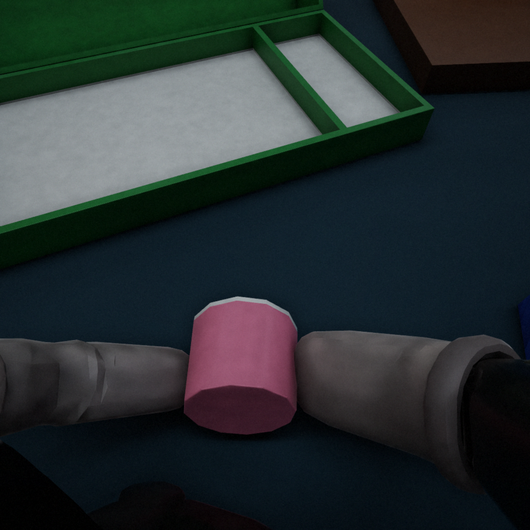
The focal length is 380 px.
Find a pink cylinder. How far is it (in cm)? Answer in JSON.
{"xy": [221, 386], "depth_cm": 7.5}
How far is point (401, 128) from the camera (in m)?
0.151
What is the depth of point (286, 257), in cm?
12.9
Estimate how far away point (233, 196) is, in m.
0.143
